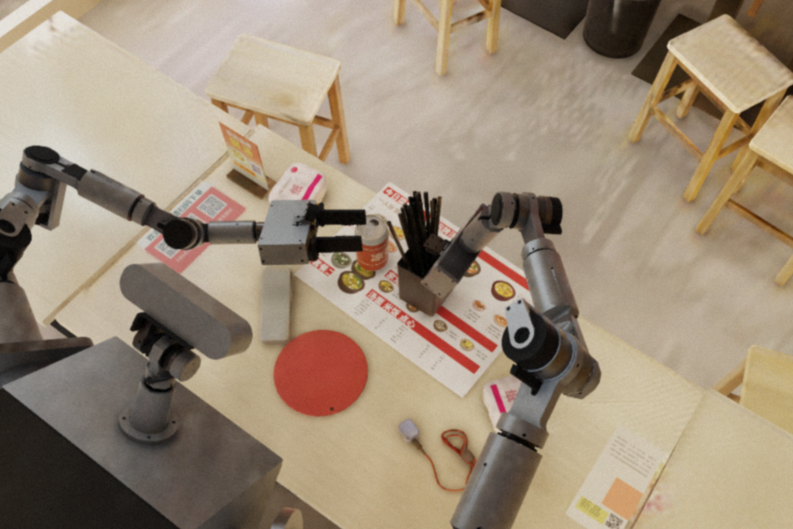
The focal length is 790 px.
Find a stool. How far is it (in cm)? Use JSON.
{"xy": [290, 97], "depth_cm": 219.0}
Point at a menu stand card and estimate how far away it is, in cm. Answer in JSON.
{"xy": [244, 168], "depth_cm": 164.8}
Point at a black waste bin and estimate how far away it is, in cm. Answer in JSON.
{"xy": [616, 17], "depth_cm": 276.4}
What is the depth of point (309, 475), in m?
1.388
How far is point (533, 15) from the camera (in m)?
3.015
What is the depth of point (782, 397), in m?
1.837
